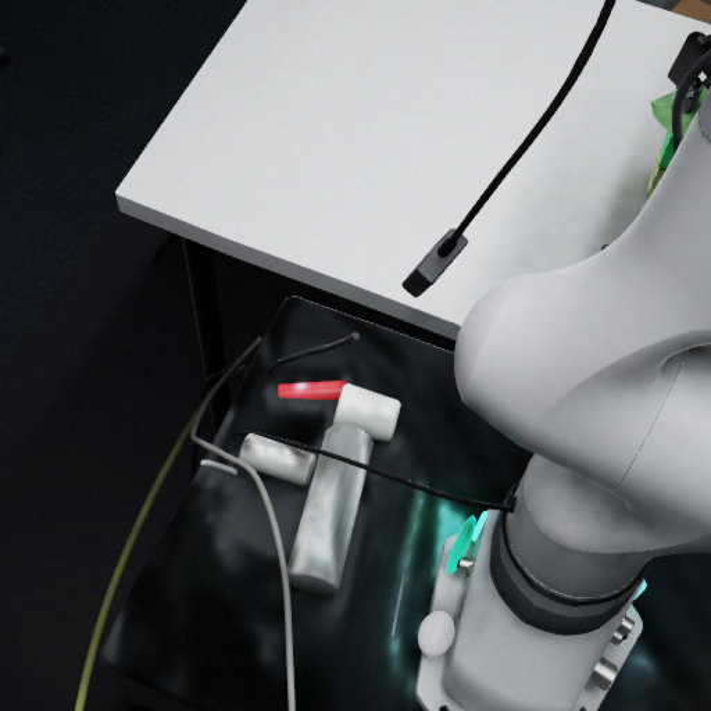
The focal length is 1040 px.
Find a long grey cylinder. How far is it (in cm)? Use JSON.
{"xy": [322, 536], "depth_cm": 92.9}
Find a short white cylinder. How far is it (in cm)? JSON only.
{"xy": [375, 411], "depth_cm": 100.0}
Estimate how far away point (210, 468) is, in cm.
99.7
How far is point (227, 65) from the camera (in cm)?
134.7
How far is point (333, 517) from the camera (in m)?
0.940
